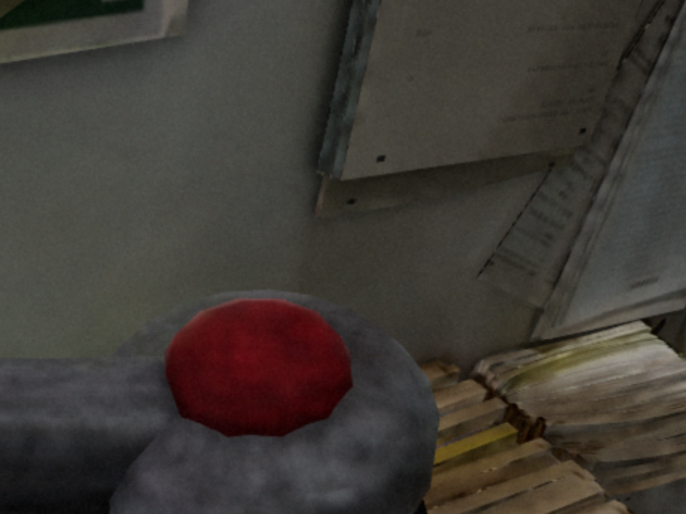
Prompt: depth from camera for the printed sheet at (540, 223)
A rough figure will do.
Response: approx. 0.71 meters

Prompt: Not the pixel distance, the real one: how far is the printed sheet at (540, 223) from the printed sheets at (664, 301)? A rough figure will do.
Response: approx. 0.24 meters

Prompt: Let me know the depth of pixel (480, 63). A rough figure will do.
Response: approx. 0.56 meters

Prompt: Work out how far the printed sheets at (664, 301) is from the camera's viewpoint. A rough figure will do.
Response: approx. 0.89 meters

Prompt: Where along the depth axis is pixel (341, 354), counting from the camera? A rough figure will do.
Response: approx. 0.13 meters

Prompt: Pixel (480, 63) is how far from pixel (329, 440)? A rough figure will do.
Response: approx. 0.46 meters

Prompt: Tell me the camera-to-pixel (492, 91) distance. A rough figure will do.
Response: approx. 0.58 meters

